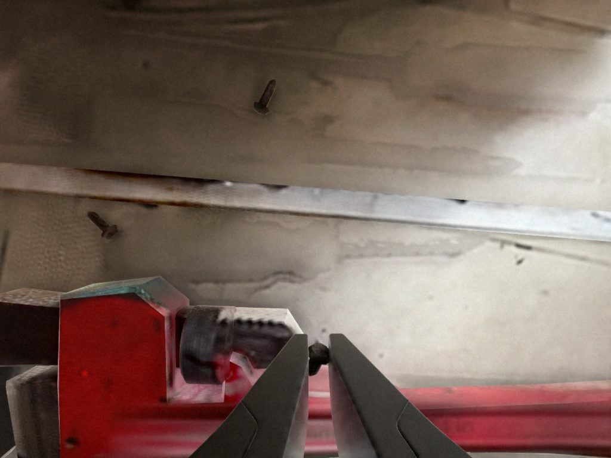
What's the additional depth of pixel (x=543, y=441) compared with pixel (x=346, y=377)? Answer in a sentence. The depth gap between pixel (x=346, y=377) and the farther pixel (x=543, y=441) is 58 millimetres.
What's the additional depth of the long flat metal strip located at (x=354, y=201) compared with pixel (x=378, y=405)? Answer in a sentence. The depth gap between pixel (x=378, y=405) and the farther long flat metal strip located at (x=354, y=201) is 79 millimetres.
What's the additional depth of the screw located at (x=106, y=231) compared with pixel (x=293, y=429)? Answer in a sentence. The depth gap between pixel (x=293, y=429) and the farther screw located at (x=106, y=231) is 76 millimetres.
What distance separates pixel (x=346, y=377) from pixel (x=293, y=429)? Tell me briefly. The distance of pixel (x=346, y=377) from pixel (x=293, y=429) is about 16 millimetres.
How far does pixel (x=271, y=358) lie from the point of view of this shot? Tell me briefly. Pixel (x=271, y=358) is at a depth of 126 millimetres.
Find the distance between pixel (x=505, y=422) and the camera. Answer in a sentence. Relative to the camera, pixel (x=505, y=422) sits at a depth of 129 millimetres.
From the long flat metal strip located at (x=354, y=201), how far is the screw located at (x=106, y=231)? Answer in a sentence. The actual distance between the long flat metal strip located at (x=354, y=201) and the screw located at (x=106, y=231) is close to 102 millimetres.
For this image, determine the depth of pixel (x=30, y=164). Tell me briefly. The camera sees pixel (x=30, y=164) at a depth of 143 millimetres.
